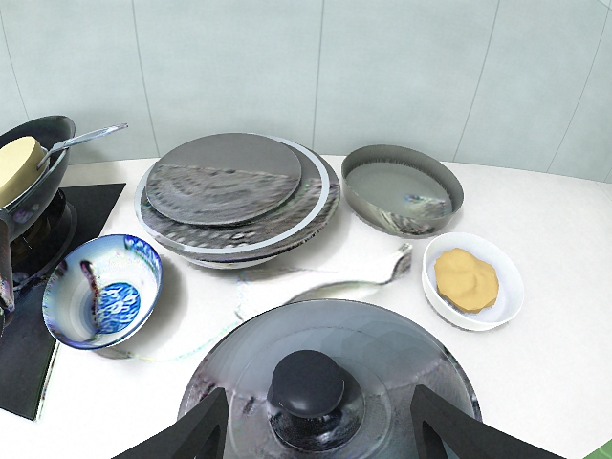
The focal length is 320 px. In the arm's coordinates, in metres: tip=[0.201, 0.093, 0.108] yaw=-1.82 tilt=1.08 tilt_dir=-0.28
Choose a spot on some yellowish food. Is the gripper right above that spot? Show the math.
Yellowish food: at (460, 269)
Spot straight below the gripper: (308, 431)
Offset right in the picture ≈ 0.200 m
Offset up in the picture ≈ 0.195 m
Picture right, in the arm's axes = (cos(yaw), sin(yaw)) = (cos(-1.82), sin(-1.82)) = (-0.247, -0.969)
Picture up, in the arm's axes = (-sin(yaw), cos(yaw)) = (0.969, -0.247)
Move = offset right × picture right + offset up × picture up = 0.200 × (-0.247, -0.969) + 0.195 × (0.969, -0.247) = (0.140, -0.242) m
New position = tip + move = (0.201, 0.093) + (0.140, -0.242) = (0.341, -0.149) m
Distance to move = √(0.140² + (-0.242)²) = 0.280 m
Lined up (within 0.02 m)? 0.280 ≥ 0.02, so no
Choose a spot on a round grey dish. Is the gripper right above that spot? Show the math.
Round grey dish: at (314, 159)
Spot straight below the gripper: (308, 431)
Offset right in the picture ≈ 0.014 m
Offset up in the picture ≈ 0.364 m
Picture right, in the arm's axes = (cos(yaw), sin(yaw)) = (cos(-1.82), sin(-1.82)) = (-0.247, -0.969)
Picture up, in the arm's axes = (-sin(yaw), cos(yaw)) = (0.969, -0.247)
Move = offset right × picture right + offset up × picture up = 0.014 × (-0.247, -0.969) + 0.364 × (0.969, -0.247) = (0.349, -0.103) m
New position = tip + move = (0.201, 0.093) + (0.349, -0.103) = (0.550, -0.010) m
Distance to move = √(0.349² + (-0.103)²) = 0.364 m
Lined up (within 0.02 m)? 0.364 ≥ 0.02, so no
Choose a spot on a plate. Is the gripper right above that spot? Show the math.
Plate: at (192, 187)
Spot straight below the gripper: (308, 431)
Offset right in the picture ≈ -0.141 m
Offset up in the picture ≈ 0.276 m
Picture right, in the arm's axes = (cos(yaw), sin(yaw)) = (cos(-1.82), sin(-1.82)) = (-0.247, -0.969)
Picture up, in the arm's axes = (-sin(yaw), cos(yaw)) = (0.969, -0.247)
Move = offset right × picture right + offset up × picture up = -0.141 × (-0.247, -0.969) + 0.276 × (0.969, -0.247) = (0.302, 0.068) m
New position = tip + move = (0.201, 0.093) + (0.302, 0.068) = (0.503, 0.161) m
Distance to move = √(0.302² + 0.068²) = 0.310 m
Lined up (within 0.02 m)? 0.310 ≥ 0.02, so no
